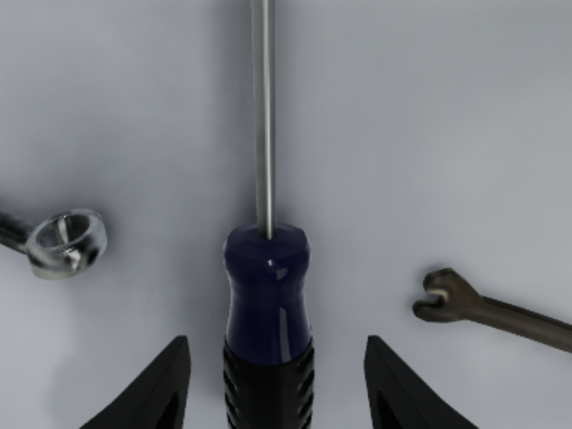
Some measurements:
Say the depth of the silver ring spanner at (63, 252).
A: 11.0 centimeters B: 21.4 centimeters C: 2.9 centimeters D: 5.6 centimeters

A

Estimate the distance from the camera to the dark brown combination wrench at (511, 321).
A: 60.1 centimeters B: 14.9 centimeters C: 29.9 centimeters D: 7.4 centimeters

B

Quick check: how far is the silver ring spanner at (63, 252) from the dark brown combination wrench at (511, 321)?
A: 16.7 centimeters B: 5.2 centimeters C: 2.9 centimeters D: 9.3 centimeters

A

Which has more distance from the camera: the spot at pixel (134, 414) or the spot at pixel (256, 261)?
A: the spot at pixel (256, 261) B: the spot at pixel (134, 414)

A

For this image, determine the depth of the spot at pixel (270, 99).
A: 3.2 centimeters B: 9.5 centimeters C: 16.5 centimeters D: 5.5 centimeters

B

